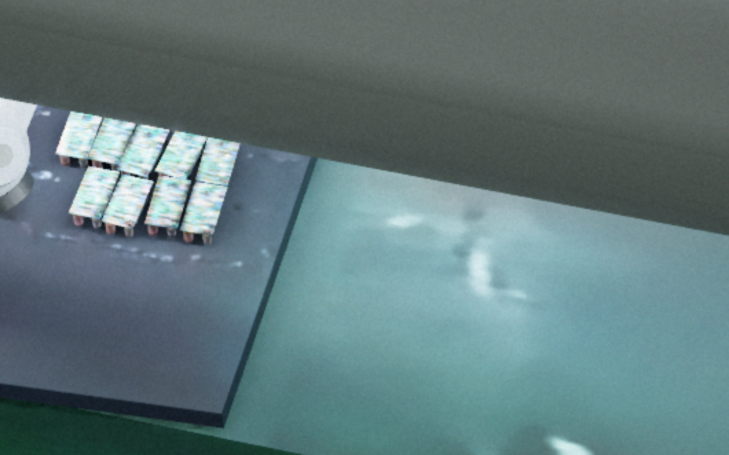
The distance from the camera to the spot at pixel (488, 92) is 2.94m.
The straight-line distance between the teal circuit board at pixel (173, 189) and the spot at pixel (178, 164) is 0.03m.
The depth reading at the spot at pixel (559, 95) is 2.93m.
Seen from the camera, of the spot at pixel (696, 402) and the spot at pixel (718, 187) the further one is the spot at pixel (696, 402).
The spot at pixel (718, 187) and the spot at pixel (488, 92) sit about 0.18m from each other.
